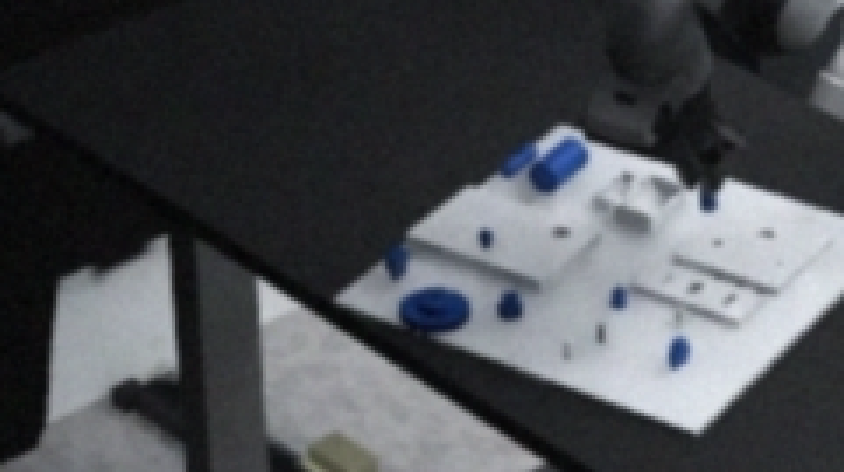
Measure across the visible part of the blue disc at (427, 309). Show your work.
True size: about 6.2 cm
Opposite edges: (399, 309), (468, 309)
Apparent size = 468 - 399 = 69 px
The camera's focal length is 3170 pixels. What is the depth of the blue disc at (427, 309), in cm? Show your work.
Depth = focal length * true size / apparent size = 3170 * 6.2 / 69 = 284.8 cm
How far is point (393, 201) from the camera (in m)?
3.03
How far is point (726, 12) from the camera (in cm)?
268.4
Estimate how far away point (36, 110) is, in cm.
313.8
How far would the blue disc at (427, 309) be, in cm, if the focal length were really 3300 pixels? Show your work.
Depth = focal length * true size / apparent size = 3300 * 6.2 / 69 = 296.5 cm
